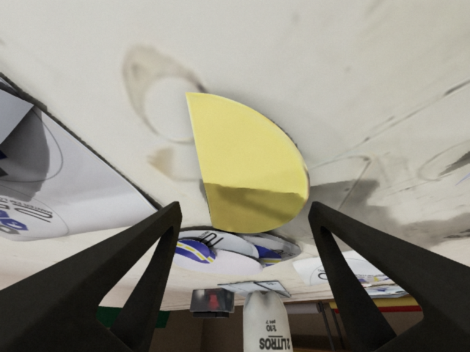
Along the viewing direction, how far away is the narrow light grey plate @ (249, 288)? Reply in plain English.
Estimated at 16.4 inches.
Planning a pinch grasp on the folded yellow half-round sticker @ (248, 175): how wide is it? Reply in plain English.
2.2 inches or so.
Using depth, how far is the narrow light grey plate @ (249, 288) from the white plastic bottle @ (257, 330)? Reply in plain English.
Around 3.2 inches.
